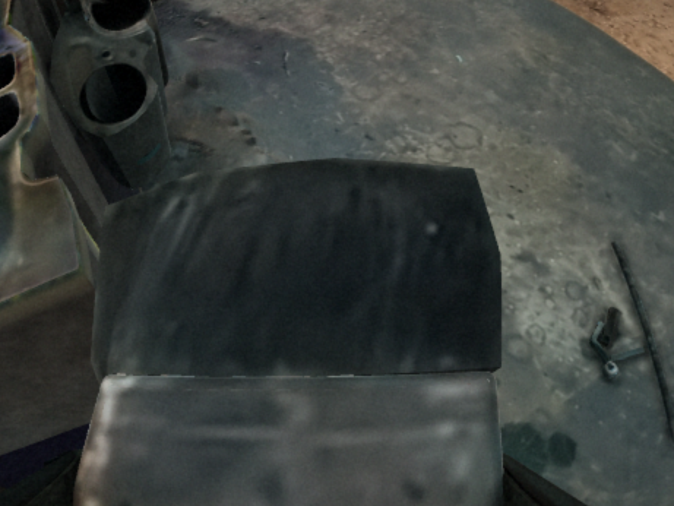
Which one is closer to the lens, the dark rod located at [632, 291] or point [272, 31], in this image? dark rod located at [632, 291]
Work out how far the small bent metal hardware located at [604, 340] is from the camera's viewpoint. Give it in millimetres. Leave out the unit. 386
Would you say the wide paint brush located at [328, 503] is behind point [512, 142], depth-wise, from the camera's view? No
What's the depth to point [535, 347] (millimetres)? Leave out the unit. 387
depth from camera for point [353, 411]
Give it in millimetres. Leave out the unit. 85
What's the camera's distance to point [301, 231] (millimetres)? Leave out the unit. 107
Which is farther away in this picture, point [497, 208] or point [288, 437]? point [497, 208]
